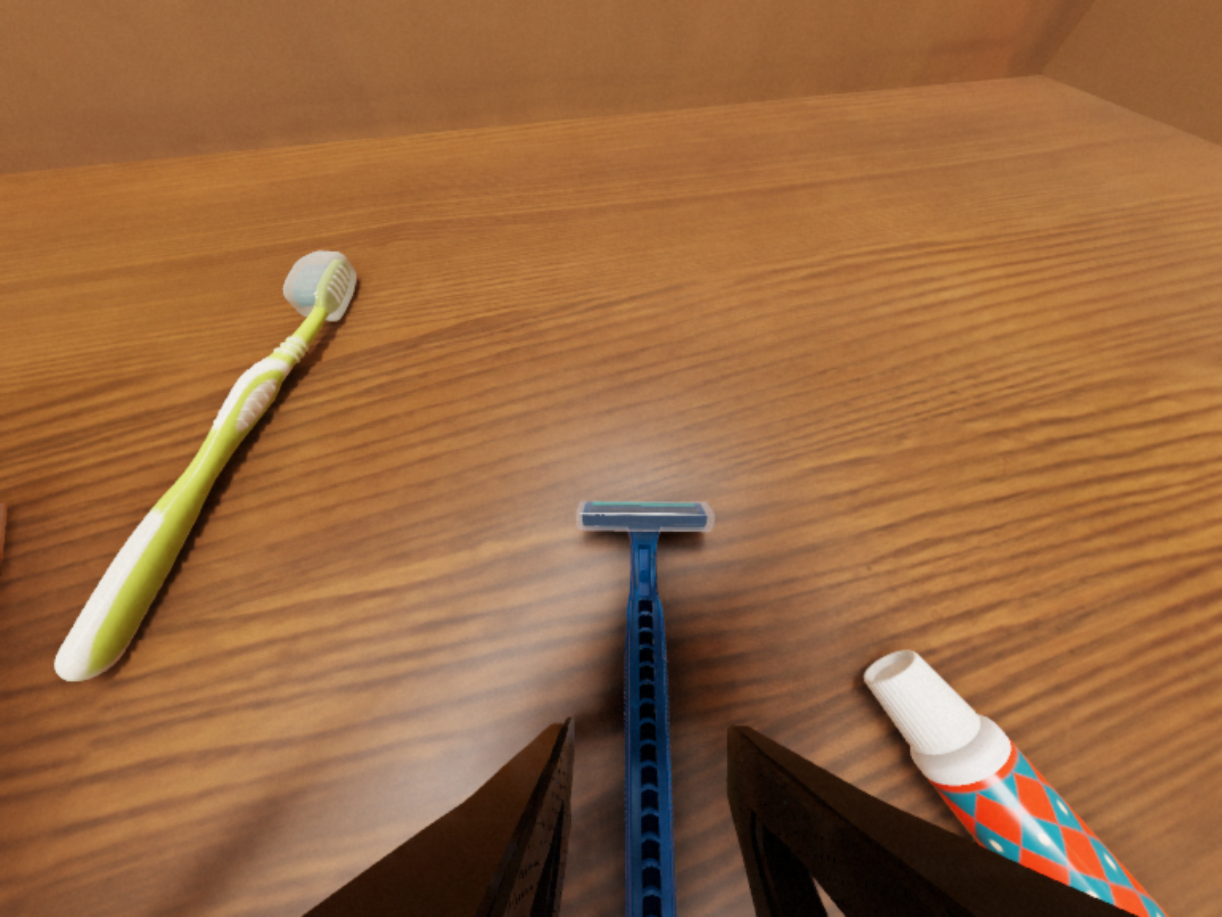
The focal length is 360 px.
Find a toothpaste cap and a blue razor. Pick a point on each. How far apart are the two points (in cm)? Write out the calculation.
Toothpaste cap: at (941, 729), depth ≈ 8.6 cm
Blue razor: at (653, 890), depth ≈ 7.9 cm
Difference across the image ≈ 7.7 cm
Depth difference = 8.6 - 7.9 = 0.7 cm
Total distance = √(difference across the image² + depth difference²) = √(7.7² + 0.7²) = 7.7 cm
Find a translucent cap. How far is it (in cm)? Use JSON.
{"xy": [311, 276], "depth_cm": 16.9}
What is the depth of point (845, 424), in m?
0.15
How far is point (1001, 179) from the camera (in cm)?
26.3
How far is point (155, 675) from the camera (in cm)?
10.6
